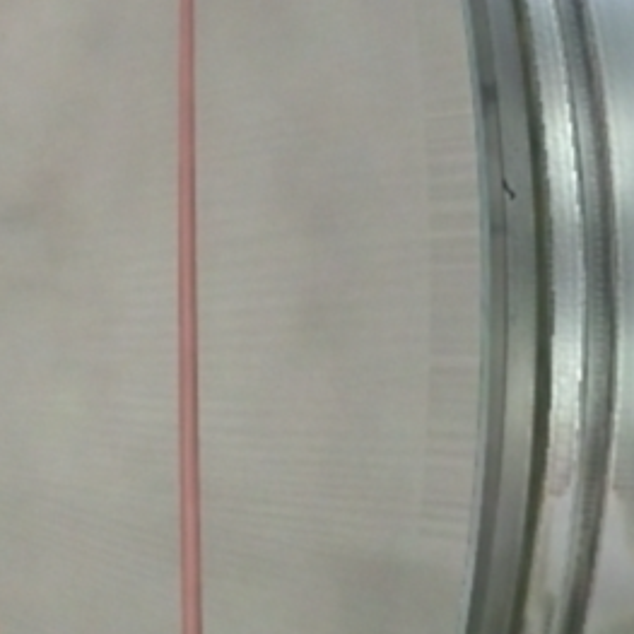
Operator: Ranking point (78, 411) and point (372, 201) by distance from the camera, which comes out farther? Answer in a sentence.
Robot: I think point (78, 411).
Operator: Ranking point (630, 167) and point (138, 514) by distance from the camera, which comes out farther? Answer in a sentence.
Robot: I think point (138, 514).
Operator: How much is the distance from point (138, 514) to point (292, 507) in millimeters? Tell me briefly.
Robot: Straight line: 69 mm.
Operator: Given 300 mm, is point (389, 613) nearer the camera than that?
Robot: yes
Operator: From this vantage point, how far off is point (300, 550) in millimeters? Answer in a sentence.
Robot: It's about 201 mm away.
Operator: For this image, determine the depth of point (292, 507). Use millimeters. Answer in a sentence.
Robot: It's 203 mm away.
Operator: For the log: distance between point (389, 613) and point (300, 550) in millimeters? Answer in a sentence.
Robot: It comes to 37 mm.
